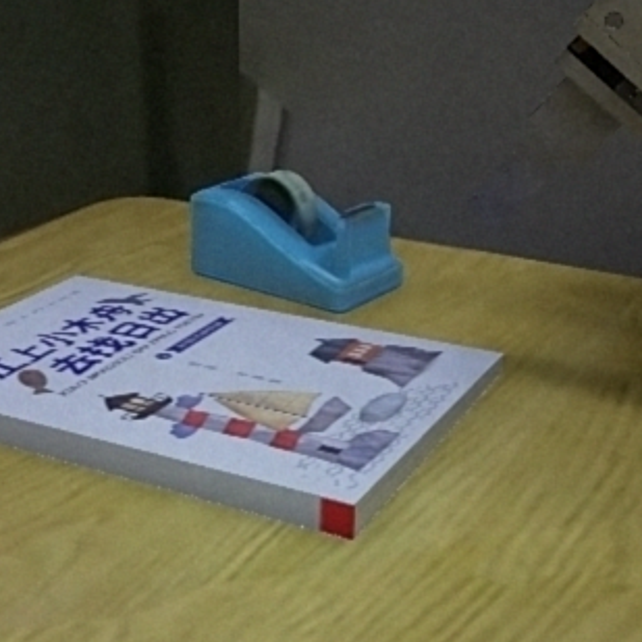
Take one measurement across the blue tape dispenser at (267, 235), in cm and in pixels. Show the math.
Actual size ≈ 10.4 cm
Opposite edges: (191, 217), (402, 268)
Size in pixels = √((402 − 191)² + (268 − 217)²) = 217 px
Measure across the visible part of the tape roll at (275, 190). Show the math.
Actual size ≈ 3.4 cm
Opposite edges: (260, 176), (317, 219)
Size in pixels = √((317 − 260)² + (219 − 176)²) = 71 px
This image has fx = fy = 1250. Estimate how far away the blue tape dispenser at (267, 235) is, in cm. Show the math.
Depth = focal length × actual size ÷ size in pixels = 1250 × 10.4 ÷ 217 = 59.9 cm
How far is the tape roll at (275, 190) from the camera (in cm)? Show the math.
Depth = focal length × actual size ÷ size in pixels = 1250 × 3.4 ÷ 71 = 59.9 cm
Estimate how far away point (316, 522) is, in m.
0.392
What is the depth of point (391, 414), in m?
0.445
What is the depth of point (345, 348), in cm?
50.6
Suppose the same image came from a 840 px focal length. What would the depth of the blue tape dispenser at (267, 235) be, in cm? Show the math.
Depth = focal length × actual size ÷ size in pixels = 840 × 10.4 ÷ 217 = 40.3 cm
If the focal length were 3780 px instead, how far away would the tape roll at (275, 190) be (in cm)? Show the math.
Depth = focal length × actual size ÷ size in pixels = 3780 × 3.4 ÷ 71 = 181.0 cm
